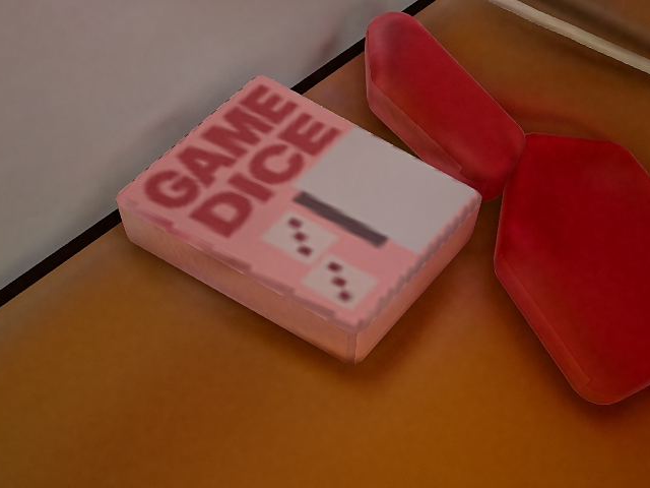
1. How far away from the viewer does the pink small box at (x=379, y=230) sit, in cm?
16.5 centimeters.
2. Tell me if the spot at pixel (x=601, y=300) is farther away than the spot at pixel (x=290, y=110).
No.
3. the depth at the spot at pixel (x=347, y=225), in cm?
16.5 centimeters.
